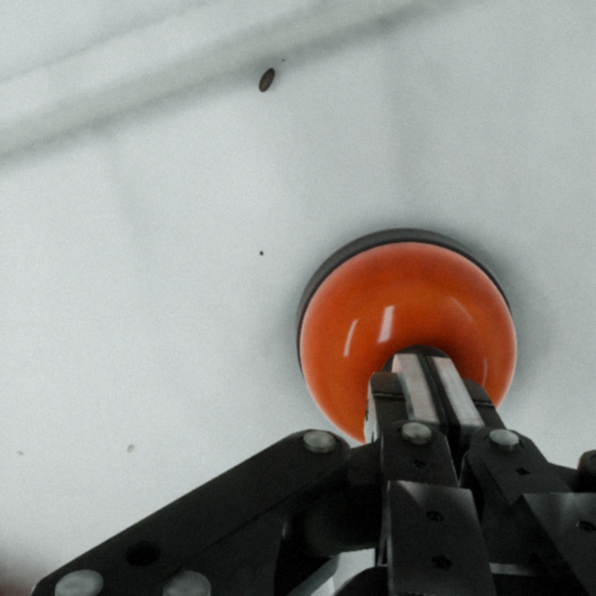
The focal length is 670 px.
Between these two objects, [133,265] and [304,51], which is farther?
[133,265]

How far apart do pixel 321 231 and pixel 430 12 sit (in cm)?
7.2

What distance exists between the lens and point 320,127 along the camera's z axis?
20.4 centimetres

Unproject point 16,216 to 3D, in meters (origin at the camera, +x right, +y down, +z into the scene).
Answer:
(-0.091, -0.026, 0.215)

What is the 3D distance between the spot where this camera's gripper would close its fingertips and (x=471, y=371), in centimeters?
2.6

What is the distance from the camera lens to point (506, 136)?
8.01 inches

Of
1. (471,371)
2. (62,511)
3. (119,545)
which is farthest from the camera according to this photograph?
(62,511)

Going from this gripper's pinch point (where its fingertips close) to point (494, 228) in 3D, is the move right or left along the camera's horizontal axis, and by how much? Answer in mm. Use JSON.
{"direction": "right", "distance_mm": 32}

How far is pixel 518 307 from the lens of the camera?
22.0 cm

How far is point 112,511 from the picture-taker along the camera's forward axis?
248 millimetres

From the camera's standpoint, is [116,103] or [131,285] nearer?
[116,103]

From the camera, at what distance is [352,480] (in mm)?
116

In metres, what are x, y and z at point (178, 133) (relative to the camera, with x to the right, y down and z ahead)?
(-0.037, -0.051, 0.206)

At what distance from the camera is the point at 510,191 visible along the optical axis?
209mm

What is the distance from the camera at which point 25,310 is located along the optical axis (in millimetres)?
225

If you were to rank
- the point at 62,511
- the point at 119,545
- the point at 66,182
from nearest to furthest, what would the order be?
1. the point at 119,545
2. the point at 66,182
3. the point at 62,511

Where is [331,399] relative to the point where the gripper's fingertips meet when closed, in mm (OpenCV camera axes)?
(-20, 5, 26)

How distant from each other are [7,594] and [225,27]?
0.746 ft

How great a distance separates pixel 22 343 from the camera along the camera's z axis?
0.229 meters

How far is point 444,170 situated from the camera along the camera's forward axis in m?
0.207

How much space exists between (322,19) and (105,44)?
5.7 cm

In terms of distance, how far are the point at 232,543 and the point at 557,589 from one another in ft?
0.145

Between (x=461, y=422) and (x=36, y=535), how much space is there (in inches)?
7.52

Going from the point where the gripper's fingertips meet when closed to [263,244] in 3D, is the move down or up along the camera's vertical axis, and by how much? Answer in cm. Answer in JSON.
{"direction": "up", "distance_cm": 4.2}

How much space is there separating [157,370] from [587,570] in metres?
0.170

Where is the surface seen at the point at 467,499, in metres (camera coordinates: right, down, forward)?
(0.024, 0.029, 0.096)
